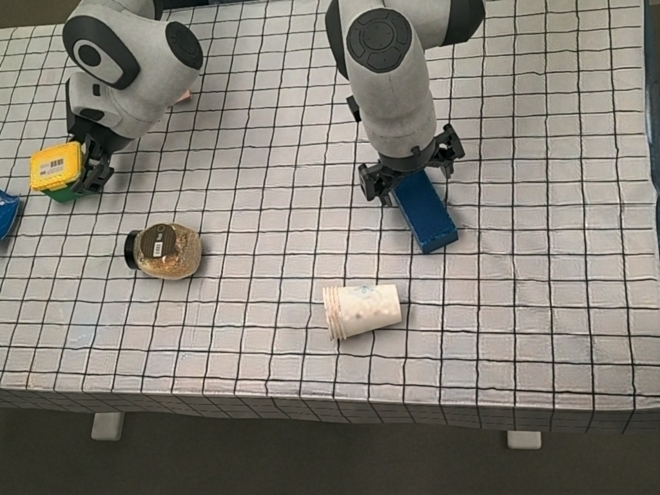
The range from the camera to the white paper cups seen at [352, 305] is 96.8 cm.
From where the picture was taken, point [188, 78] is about 100.7 cm away.
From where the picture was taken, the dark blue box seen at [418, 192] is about 104.8 cm away.
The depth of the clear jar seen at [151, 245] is 106.6 cm.
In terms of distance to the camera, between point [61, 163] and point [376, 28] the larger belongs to point [61, 163].
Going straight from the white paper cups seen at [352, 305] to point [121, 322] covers 37.2 cm.
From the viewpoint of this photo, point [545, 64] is 112.9 cm away.
